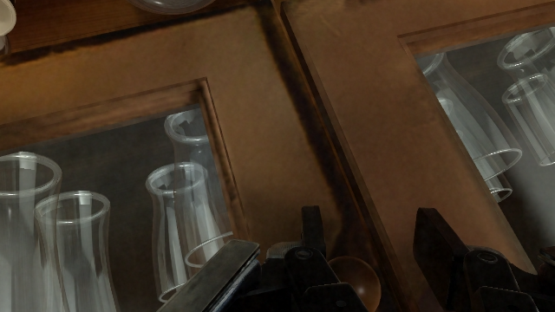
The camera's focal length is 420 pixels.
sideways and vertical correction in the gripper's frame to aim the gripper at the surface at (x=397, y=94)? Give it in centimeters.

2.9 centimeters right / 4.3 centimeters up

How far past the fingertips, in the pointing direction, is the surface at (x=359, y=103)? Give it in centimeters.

7.5 centimeters

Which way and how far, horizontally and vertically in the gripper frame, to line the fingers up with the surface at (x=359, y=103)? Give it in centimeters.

0.7 centimeters right / 3.8 centimeters up

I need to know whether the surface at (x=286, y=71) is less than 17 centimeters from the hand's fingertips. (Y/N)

Y

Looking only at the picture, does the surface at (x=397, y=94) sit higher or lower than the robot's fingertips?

higher

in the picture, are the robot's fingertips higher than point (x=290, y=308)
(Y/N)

Y

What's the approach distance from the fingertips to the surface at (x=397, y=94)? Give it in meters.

0.081 meters

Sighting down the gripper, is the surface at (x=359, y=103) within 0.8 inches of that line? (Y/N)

N

